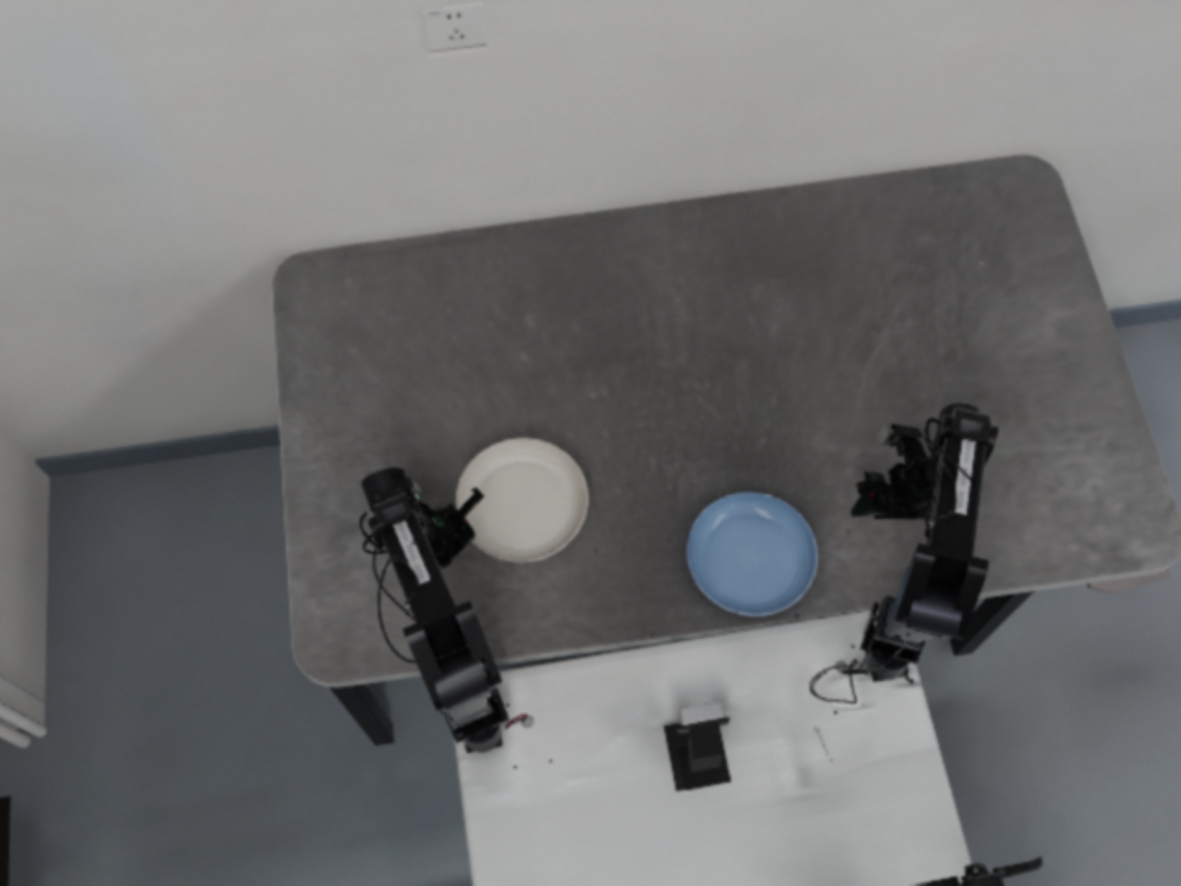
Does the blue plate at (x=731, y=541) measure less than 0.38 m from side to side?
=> Yes.
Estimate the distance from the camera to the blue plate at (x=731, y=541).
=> 2.03 m.
